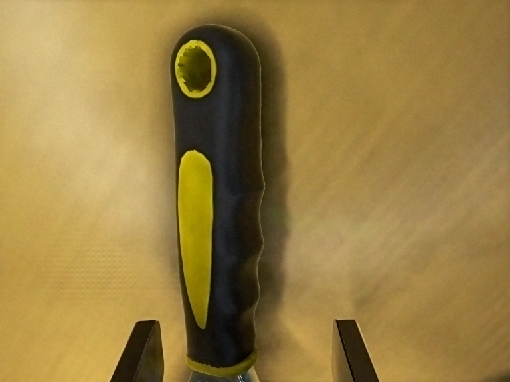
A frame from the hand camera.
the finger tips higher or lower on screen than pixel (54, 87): lower
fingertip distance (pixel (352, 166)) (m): 0.065
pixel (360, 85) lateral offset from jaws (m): 0.034 to the right
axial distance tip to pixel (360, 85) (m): 0.021
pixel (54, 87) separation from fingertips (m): 0.098
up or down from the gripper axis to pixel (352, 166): up
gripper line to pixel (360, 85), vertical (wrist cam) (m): 0.076 up
